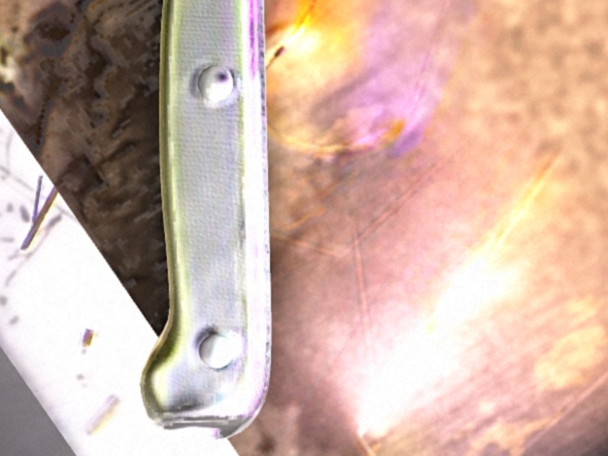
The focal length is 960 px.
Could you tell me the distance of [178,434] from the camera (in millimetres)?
167

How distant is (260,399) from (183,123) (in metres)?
0.049

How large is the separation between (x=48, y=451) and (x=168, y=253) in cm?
59.0

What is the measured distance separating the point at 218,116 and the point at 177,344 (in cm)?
4.0

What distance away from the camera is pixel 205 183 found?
0.161 meters

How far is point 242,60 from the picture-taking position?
6.29 inches

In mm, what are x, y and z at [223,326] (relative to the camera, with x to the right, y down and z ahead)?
(-14, 17, 164)

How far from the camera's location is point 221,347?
163 millimetres

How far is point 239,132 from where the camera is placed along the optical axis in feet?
0.528

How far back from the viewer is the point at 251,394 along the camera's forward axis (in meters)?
0.166

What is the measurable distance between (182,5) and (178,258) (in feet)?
0.139

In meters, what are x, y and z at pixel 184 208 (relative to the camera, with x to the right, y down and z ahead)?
(-0.020, -0.003, 0.161)

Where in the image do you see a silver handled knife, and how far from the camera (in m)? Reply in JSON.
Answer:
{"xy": [226, 377], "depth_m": 0.165}

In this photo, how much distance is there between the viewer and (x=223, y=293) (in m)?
0.163

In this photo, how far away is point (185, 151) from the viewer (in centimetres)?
16.0
